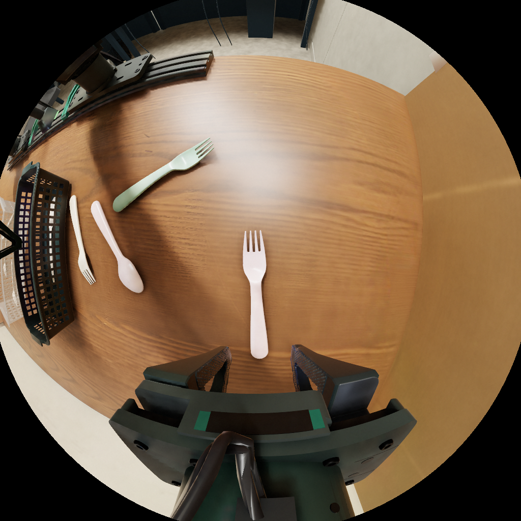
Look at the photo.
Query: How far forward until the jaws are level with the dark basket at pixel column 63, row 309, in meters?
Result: 0.055 meters in the pointing direction.
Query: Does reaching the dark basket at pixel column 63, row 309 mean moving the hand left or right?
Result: Hmm, left.
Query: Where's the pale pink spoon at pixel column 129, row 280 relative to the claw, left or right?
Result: The pale pink spoon at pixel column 129, row 280? left.
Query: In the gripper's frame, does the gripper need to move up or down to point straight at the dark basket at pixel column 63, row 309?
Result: Move the gripper down.
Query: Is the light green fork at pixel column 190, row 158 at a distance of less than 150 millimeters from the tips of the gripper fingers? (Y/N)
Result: N
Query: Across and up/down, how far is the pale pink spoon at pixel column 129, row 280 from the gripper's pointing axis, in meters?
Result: The gripper should go 0.170 meters left and 0.037 meters up.
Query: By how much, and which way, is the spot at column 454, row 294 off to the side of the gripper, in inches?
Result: Roughly 9.5 inches right.
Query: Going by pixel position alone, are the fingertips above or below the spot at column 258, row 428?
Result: The fingertips appear above the spot at column 258, row 428 in the picture.
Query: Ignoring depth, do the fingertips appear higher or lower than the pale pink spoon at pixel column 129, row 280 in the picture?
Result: The fingertips are lower in the picture.
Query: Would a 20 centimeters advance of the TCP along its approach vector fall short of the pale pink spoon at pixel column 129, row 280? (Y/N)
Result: N
